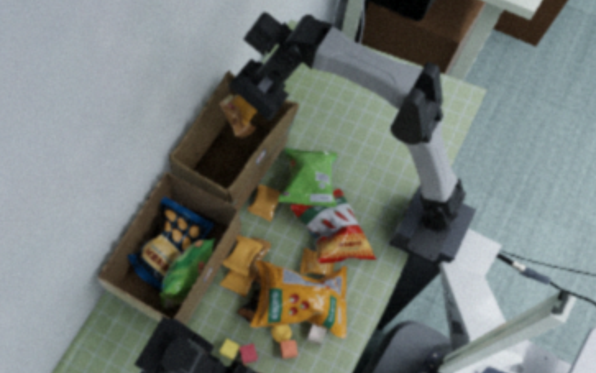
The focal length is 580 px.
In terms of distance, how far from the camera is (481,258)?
144.1 centimetres

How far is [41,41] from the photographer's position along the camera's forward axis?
2.506ft

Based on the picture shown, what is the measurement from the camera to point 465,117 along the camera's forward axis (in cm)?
166.7

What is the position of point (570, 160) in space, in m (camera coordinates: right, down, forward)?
(1.033, -0.088, 2.483)

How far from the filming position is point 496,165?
8.041 ft

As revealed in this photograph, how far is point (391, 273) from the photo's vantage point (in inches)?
57.34

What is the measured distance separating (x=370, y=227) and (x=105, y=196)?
0.677 metres

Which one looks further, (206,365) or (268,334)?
(268,334)

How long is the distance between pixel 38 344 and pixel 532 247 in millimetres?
1825

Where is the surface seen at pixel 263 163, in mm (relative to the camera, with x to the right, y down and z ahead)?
(-93, -55, 1467)

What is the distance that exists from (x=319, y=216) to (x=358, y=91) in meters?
0.434

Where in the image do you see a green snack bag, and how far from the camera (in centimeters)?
(301,189), 144.8 centimeters

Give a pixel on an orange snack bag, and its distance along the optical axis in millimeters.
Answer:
(299, 293), 1306 millimeters

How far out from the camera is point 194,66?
4.280 feet

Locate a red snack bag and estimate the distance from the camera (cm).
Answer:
[322, 224], 143.7 cm

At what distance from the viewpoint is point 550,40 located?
2.736 m

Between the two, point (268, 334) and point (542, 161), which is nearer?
point (268, 334)

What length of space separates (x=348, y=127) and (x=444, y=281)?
1.562 ft

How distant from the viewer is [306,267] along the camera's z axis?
1.427m
